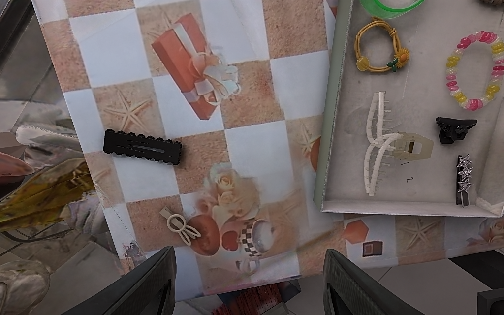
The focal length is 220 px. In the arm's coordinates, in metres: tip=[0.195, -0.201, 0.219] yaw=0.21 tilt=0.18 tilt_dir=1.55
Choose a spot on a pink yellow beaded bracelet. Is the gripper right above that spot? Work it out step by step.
Pink yellow beaded bracelet: at (497, 57)
Where the gripper would land: (244, 166)
Gap right in the picture ≈ 0.270 m
Gap up in the picture ≈ 0.124 m
Picture right, in the arm's axes = (cos(yaw), sin(yaw)) = (cos(0.21), sin(0.21)) = (0.978, 0.208)
Picture up, in the arm's axes = (-sin(yaw), cos(yaw)) = (-0.208, 0.978)
Move = gap right · picture right + gap up · picture up = 0.270 · (0.978, 0.208) + 0.124 · (-0.208, 0.978) = (0.238, 0.177) m
Goal = tip + move = (0.195, -0.201) + (0.238, 0.177) = (0.433, -0.024) m
Distance to move = √(0.238² + 0.177²) = 0.297 m
Lined up (within 0.02 m)? 0.297 ≥ 0.02, so no
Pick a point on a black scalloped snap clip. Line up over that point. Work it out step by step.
Black scalloped snap clip: at (110, 147)
Where the gripper would land: (244, 166)
Gap right in the picture ≈ -0.147 m
Gap up in the picture ≈ 0.022 m
Picture right, in the arm's axes = (cos(yaw), sin(yaw)) = (cos(0.21), sin(0.21)) = (0.978, 0.208)
Picture up, in the arm's axes = (-sin(yaw), cos(yaw)) = (-0.208, 0.978)
Move = gap right · picture right + gap up · picture up = -0.147 · (0.978, 0.208) + 0.022 · (-0.208, 0.978) = (-0.148, -0.009) m
Goal = tip + move = (0.195, -0.201) + (-0.148, -0.009) = (0.047, -0.210) m
Distance to move = √((-0.148)² + (-0.009)²) = 0.148 m
Already lined up (within 0.02 m)? 0.148 ≥ 0.02, so no
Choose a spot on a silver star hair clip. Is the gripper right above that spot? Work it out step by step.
Silver star hair clip: at (464, 184)
Where the gripper would land: (244, 166)
Gap right in the picture ≈ 0.262 m
Gap up in the picture ≈ -0.018 m
Picture right, in the arm's axes = (cos(yaw), sin(yaw)) = (cos(0.21), sin(0.21)) = (0.978, 0.208)
Picture up, in the arm's axes = (-sin(yaw), cos(yaw)) = (-0.208, 0.978)
Move = gap right · picture right + gap up · picture up = 0.262 · (0.978, 0.208) + (-0.018) · (-0.208, 0.978) = (0.260, 0.037) m
Goal = tip + move = (0.195, -0.201) + (0.260, 0.037) = (0.455, -0.164) m
Distance to move = √(0.260² + 0.037²) = 0.263 m
Lined up (within 0.02 m)? 0.263 ≥ 0.02, so no
